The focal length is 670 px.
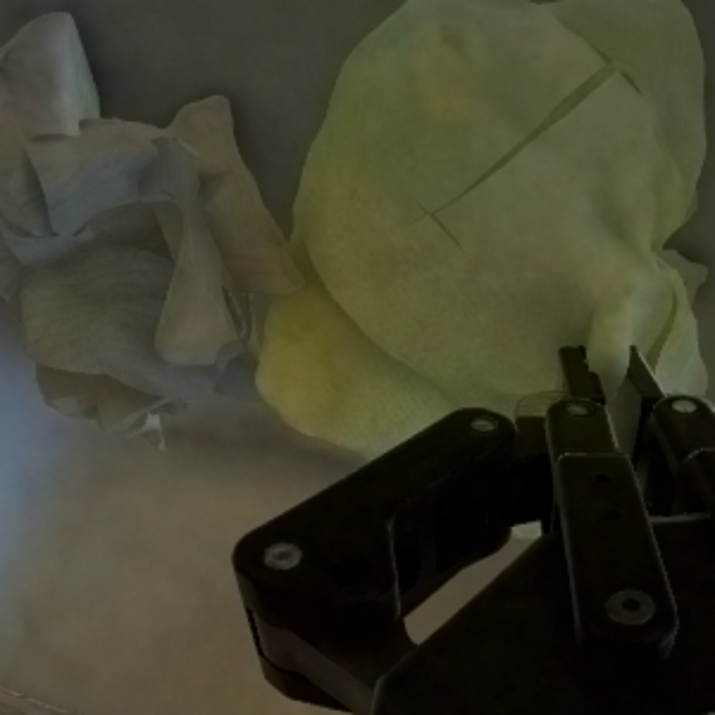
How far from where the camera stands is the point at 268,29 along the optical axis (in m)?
0.221

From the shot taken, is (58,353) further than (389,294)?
Yes

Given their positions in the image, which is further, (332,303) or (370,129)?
(332,303)

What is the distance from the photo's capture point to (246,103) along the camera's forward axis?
24.0 cm

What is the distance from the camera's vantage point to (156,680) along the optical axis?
26.4cm

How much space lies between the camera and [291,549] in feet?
0.301

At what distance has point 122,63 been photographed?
0.778 feet

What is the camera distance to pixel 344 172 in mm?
175

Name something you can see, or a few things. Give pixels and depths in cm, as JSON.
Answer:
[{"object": "light grey cloth", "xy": [103, 220], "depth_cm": 21.4}, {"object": "light green cloth", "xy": [468, 139], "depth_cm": 14.4}]

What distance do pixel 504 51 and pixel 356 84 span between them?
4.5cm

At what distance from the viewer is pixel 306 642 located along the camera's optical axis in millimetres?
87

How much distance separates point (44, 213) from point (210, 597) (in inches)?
7.42

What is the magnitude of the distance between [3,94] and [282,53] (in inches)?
4.01

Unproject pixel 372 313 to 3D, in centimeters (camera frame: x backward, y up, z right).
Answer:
(-18.9, 1.2, 0.4)

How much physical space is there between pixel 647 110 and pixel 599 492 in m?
0.095

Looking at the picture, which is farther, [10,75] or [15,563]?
[15,563]

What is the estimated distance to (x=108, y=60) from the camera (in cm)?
23.7

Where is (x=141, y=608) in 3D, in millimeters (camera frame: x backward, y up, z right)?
(-290, -118, -102)
